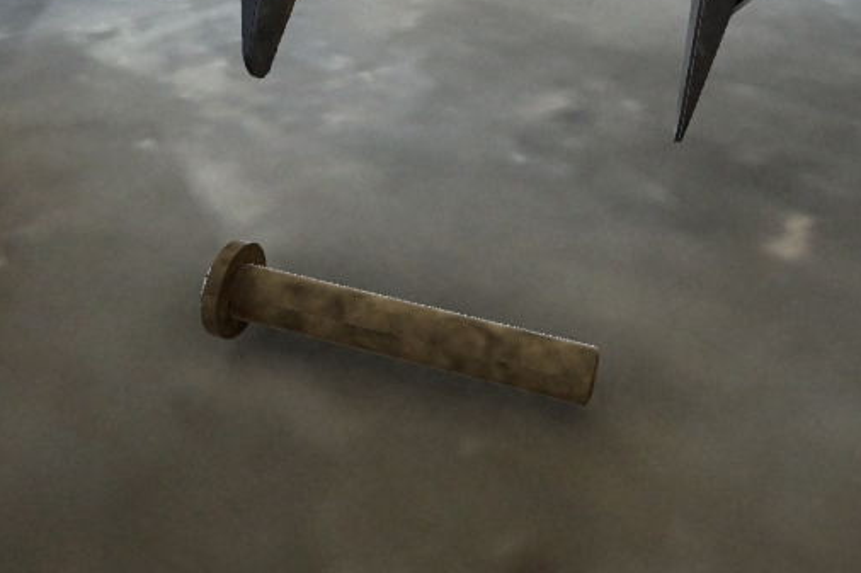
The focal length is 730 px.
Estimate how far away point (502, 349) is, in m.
0.115
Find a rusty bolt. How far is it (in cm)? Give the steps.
Position in the image: (460, 339)
Edge pixels: (204, 282), (595, 379)
Size in the image = √((595 - 204)² + (379 - 282)²) = 403 px
Actual size ≈ 6.4 cm
Depth = focal length × actual size / size in the image = 730 × 6.4 / 403 = 11.6 cm
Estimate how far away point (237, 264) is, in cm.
12.1
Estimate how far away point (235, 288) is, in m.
0.121
